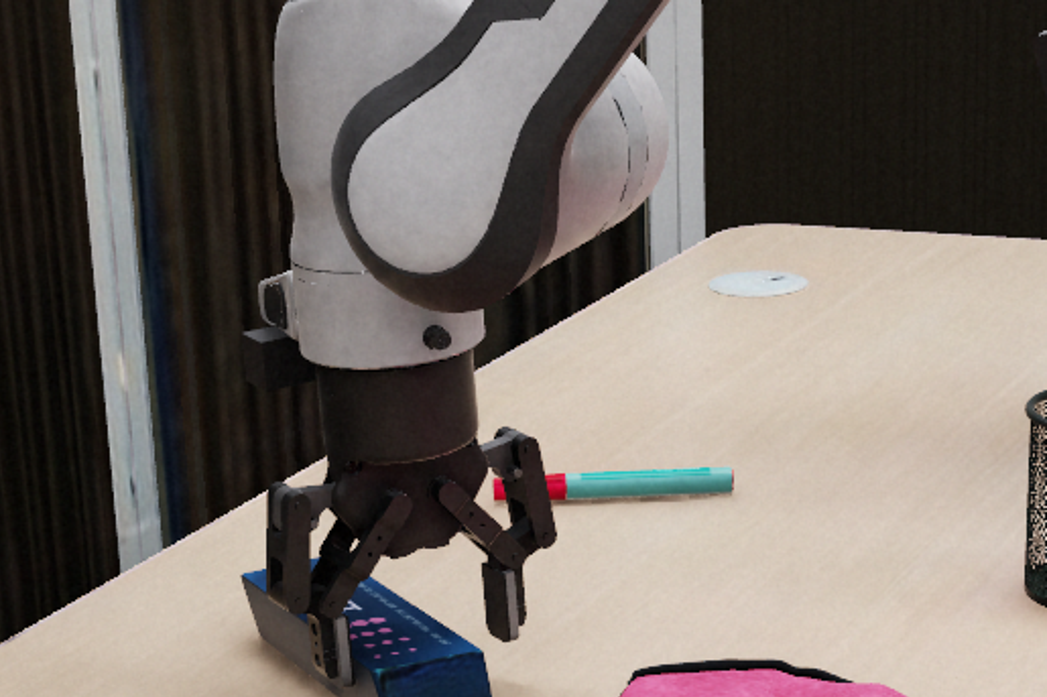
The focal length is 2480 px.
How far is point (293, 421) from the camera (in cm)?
212.9
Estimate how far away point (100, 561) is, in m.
2.068
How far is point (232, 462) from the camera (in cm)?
212.7
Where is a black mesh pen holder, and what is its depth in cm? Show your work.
Position in the image: (1037, 586)
Opposite edges: (1034, 394), (1034, 600)
Apparent size = 600 - 394 = 206 px
Physical size ≈ 10.8 cm
Depth = focal length × physical size / apparent size = 2480 × 10.8 / 206 = 130.0 cm
